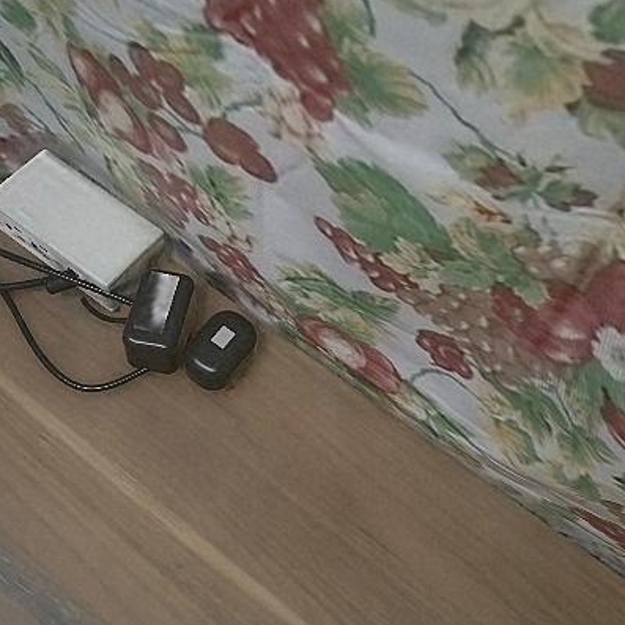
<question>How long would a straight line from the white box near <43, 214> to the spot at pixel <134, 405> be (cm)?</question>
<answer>About 17.6 centimeters apart.</answer>
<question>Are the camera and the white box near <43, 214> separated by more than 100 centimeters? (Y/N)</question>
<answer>N</answer>
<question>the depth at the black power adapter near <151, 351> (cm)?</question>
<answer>Its depth is about 64.0 centimeters.</answer>
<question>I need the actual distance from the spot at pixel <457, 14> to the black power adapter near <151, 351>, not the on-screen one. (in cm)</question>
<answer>About 39.3 centimeters apart.</answer>
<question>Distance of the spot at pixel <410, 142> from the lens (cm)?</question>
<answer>The depth is 40.7 centimeters.</answer>
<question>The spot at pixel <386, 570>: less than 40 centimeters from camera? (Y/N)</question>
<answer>N</answer>
